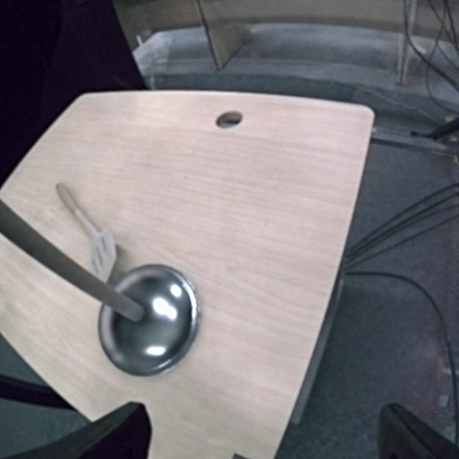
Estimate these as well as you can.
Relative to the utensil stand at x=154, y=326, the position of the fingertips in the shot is lower.
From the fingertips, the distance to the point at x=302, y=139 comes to 448 millimeters.
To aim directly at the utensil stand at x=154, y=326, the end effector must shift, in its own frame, down.
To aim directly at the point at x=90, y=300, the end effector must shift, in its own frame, down.
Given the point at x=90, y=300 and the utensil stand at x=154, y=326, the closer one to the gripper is the utensil stand.
